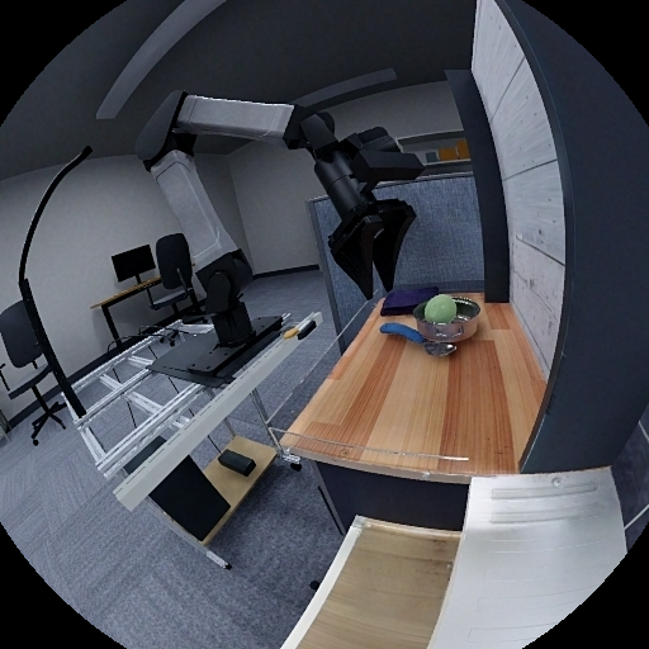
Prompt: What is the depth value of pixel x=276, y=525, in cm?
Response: 64.0cm, roughly.

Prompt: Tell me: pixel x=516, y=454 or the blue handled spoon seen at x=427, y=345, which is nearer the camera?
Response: Pixel x=516, y=454, it seems.

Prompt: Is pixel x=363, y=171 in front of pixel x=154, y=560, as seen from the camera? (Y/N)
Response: Y

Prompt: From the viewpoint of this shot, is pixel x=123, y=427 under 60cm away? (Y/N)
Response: N

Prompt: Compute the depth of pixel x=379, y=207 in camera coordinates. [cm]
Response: Its depth is about 27.9cm.

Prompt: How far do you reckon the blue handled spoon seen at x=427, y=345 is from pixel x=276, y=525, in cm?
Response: Straight line: 73.8cm.

